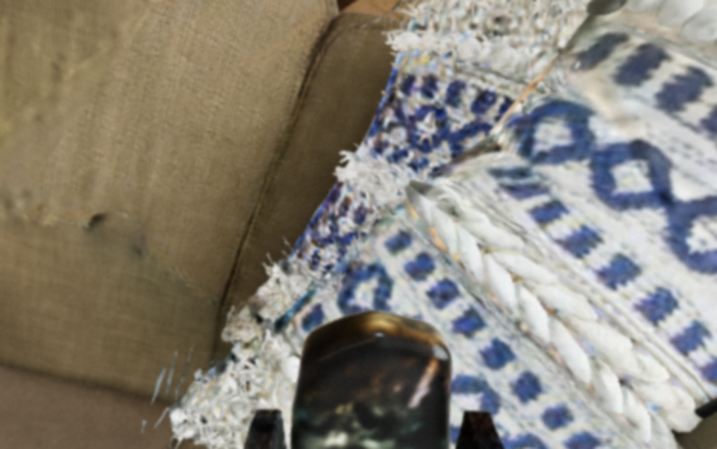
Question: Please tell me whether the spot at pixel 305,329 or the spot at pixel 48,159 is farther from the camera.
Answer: The spot at pixel 48,159

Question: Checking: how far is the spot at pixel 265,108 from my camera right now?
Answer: Approx. 38.3 centimetres

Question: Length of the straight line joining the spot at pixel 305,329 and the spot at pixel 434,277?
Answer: Approx. 8.5 centimetres

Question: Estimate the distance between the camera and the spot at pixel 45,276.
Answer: Approx. 41.0 centimetres

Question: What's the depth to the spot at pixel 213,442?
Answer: Approx. 20.8 centimetres

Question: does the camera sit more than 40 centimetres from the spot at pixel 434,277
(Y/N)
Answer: N

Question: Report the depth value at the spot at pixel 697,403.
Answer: Approx. 16.3 centimetres

